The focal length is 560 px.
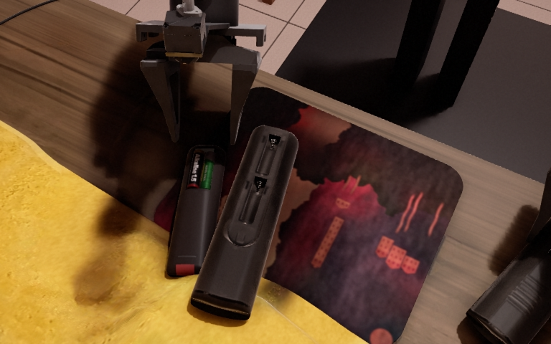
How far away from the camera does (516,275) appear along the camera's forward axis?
442 mm

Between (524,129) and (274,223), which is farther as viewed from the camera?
(524,129)

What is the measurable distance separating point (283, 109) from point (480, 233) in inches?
8.54

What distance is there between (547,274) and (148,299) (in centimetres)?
30.9

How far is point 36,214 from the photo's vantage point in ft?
1.546

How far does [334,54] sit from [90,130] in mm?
820

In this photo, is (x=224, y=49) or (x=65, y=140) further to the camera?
(x=65, y=140)

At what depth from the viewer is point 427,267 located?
1.544 ft

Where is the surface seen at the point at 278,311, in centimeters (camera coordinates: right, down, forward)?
(0.3, 10.9, 43.8)

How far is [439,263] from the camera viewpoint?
47.6 cm

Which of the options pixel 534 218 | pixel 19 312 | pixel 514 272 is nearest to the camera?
pixel 19 312

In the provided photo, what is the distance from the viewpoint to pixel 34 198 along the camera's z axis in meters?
0.481

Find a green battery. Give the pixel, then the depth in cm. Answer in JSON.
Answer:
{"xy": [206, 182], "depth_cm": 48.6}

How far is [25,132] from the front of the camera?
0.541 meters

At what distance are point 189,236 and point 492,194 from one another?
275mm

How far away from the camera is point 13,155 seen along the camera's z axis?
50.2cm

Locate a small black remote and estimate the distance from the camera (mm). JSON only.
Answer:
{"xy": [194, 239], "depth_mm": 451}

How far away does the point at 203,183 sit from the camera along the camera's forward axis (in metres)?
0.485

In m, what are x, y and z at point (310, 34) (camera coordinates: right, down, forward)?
(0.080, -0.318, 1.299)
